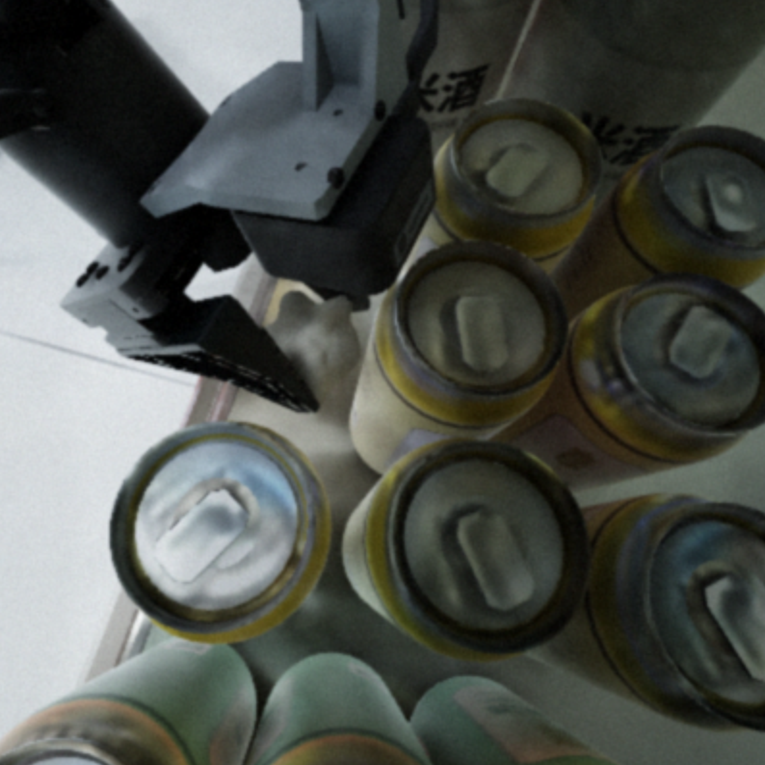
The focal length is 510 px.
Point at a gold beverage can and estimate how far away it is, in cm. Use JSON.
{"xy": [715, 631], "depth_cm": 13.9}
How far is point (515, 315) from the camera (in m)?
0.170
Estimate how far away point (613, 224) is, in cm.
20.4
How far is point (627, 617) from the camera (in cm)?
14.1
